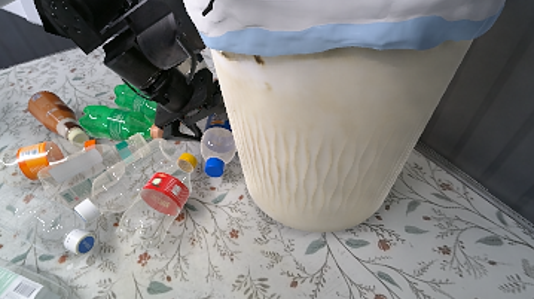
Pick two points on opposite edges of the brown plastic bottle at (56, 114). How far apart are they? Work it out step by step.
Physical span ≈ 5.6 cm
Endpoints: (44, 127), (66, 105)
Span in pixels = sqrt((66 - 44)^2 + (127 - 105)^2) = 31 px
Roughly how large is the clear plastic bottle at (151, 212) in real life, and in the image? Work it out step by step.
Physical span ≈ 14.5 cm
Endpoints: (132, 245), (184, 159)
Span in pixels = sqrt((184 - 132)^2 + (245 - 159)^2) = 100 px
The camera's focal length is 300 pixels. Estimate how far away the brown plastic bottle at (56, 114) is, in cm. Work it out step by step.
Depth = focal length * physical span / span in pixels = 300 * 5.6 / 31 = 54.2 cm
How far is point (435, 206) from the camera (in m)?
0.43
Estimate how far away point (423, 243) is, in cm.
39.5
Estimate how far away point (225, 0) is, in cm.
20.3
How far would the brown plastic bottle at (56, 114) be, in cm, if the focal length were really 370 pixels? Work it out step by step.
Depth = focal length * physical span / span in pixels = 370 * 5.6 / 31 = 66.8 cm
